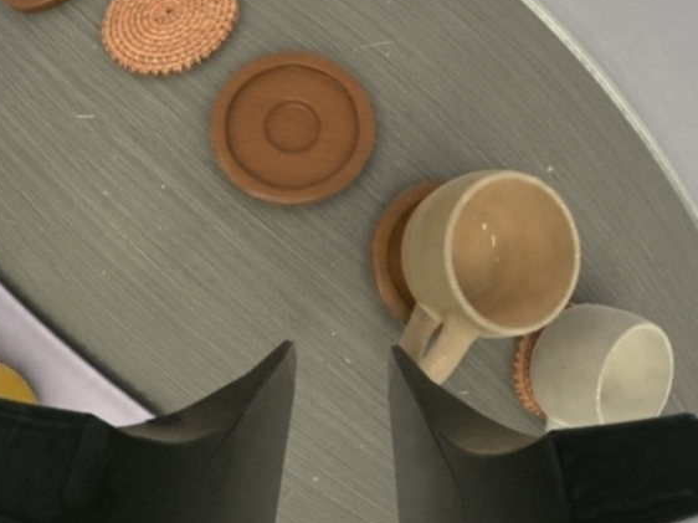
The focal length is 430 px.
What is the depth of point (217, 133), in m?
0.262
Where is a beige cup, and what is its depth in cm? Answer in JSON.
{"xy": [489, 220], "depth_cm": 28.8}
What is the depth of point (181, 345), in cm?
27.7
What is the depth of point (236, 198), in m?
0.279
